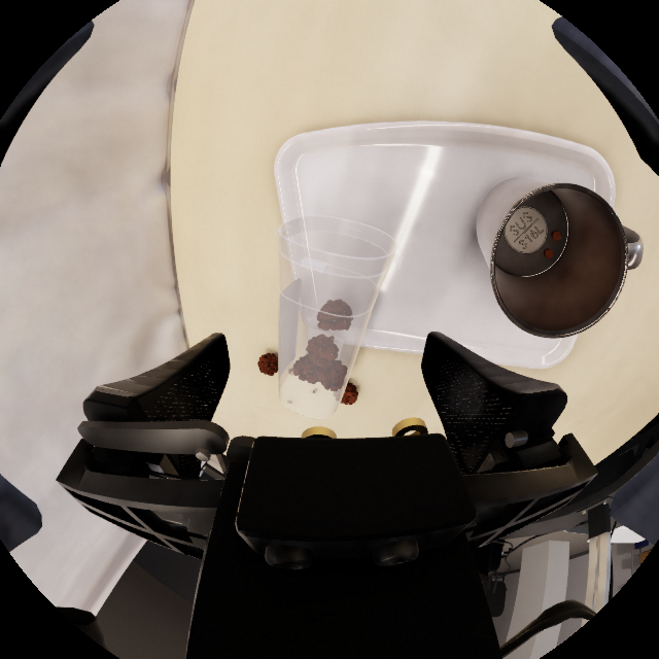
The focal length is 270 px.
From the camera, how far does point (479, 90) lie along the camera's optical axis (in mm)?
110

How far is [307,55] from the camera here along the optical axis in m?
0.13

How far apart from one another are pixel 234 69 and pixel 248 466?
287 mm

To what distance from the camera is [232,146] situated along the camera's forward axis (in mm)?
199

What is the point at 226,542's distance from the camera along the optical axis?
2.4cm

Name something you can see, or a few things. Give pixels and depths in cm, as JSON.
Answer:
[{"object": "steel mug", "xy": [555, 254], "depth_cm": 14.7}, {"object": "clear container", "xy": [312, 265], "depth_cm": 14.2}]

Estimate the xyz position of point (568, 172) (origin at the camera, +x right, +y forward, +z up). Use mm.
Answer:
(167, 111, 110)

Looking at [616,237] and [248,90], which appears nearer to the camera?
[616,237]

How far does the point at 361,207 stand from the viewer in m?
0.19

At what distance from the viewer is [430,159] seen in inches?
5.99

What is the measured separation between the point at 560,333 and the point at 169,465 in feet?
0.61

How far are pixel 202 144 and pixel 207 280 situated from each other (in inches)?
6.49

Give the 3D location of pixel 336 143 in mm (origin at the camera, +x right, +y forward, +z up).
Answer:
(5, 166, 137)

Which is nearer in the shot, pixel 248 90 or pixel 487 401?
pixel 487 401

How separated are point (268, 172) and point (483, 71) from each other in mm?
193

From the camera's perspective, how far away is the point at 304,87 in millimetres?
149

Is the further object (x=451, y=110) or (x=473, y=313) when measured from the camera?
(x=473, y=313)

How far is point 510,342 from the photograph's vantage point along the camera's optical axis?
204 mm
